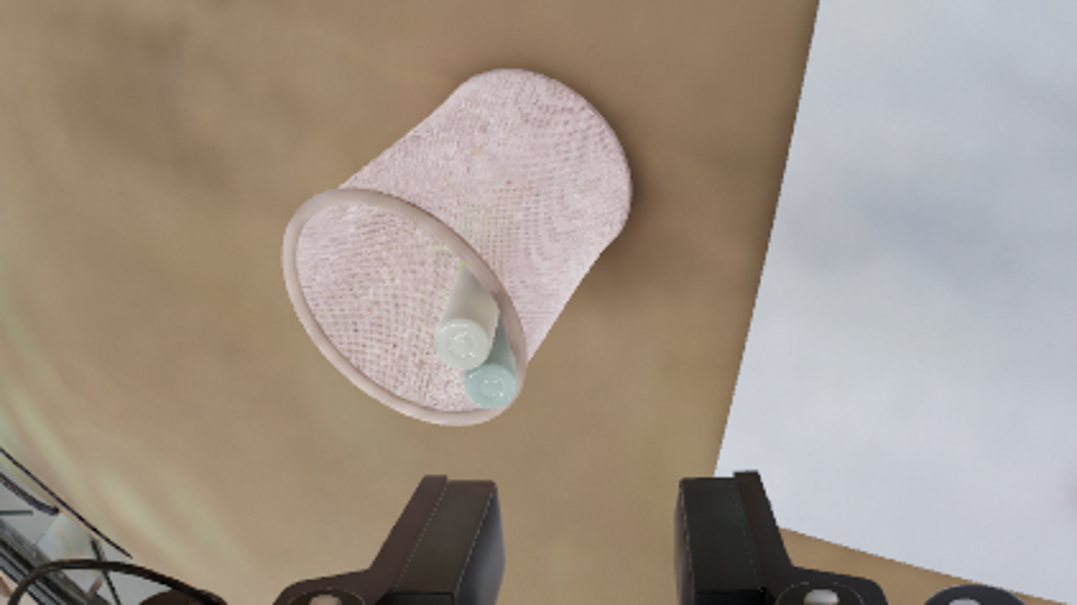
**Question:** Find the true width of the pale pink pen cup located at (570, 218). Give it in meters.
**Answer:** 0.078 meters

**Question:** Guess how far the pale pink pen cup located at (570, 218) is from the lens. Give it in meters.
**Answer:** 0.282 meters

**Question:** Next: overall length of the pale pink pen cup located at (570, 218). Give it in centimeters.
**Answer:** 12.8 centimeters

